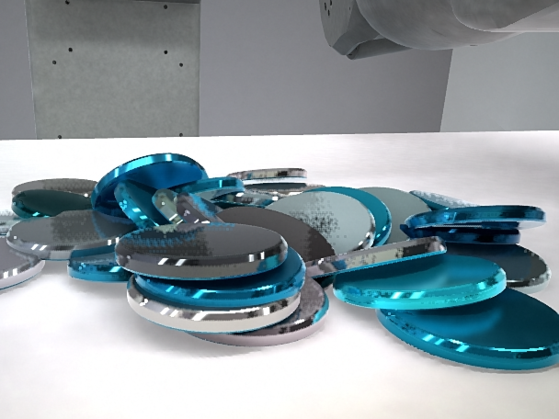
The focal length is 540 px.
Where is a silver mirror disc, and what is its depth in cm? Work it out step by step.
Pixel: (180, 319)
Opposite edges: (127, 300), (289, 315)
Size in the image = sqrt((289 - 127)^2 + (315 - 300)^2) = 163 px
Actual size: about 2.4 cm
Depth = focal length * actual size / size in the image = 540 * 2.4 / 163 = 8.0 cm
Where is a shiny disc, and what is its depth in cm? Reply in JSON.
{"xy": [81, 241], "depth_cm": 10.4}
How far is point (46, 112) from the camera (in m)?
0.571
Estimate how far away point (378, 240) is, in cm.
11.4
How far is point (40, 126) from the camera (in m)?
0.575
